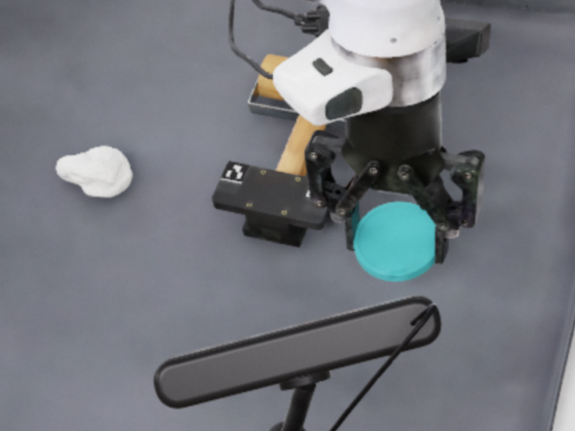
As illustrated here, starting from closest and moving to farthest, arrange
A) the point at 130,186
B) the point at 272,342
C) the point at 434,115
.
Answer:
the point at 272,342 → the point at 434,115 → the point at 130,186

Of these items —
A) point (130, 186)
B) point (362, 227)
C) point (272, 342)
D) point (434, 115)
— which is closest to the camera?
point (272, 342)

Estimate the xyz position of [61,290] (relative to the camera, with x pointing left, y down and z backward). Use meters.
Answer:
(0.196, 0.065, -1.785)

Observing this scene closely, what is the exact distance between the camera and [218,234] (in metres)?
1.797

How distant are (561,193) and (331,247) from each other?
0.675 ft

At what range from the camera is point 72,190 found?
1845mm

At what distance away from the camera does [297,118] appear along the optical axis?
1.837 m

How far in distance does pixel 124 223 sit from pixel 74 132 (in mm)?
119

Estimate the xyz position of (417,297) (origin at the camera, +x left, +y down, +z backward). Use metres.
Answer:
(-0.077, 0.048, -1.204)

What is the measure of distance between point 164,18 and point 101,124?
0.435 ft

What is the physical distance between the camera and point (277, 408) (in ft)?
5.535

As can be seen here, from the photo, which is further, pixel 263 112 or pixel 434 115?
pixel 263 112

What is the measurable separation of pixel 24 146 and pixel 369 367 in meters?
0.407

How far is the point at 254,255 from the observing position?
1779mm

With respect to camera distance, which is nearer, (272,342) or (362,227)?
(272,342)

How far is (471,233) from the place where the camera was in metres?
1.762

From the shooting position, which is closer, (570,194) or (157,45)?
(570,194)

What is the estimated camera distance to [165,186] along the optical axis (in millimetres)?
1834

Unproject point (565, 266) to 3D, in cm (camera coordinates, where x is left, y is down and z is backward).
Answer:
(-23.6, 4.4, -172.9)

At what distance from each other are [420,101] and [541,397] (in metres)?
0.281

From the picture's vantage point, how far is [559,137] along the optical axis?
1808 millimetres

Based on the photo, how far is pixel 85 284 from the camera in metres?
1.785

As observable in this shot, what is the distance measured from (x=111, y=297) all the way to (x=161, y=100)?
8.52 inches
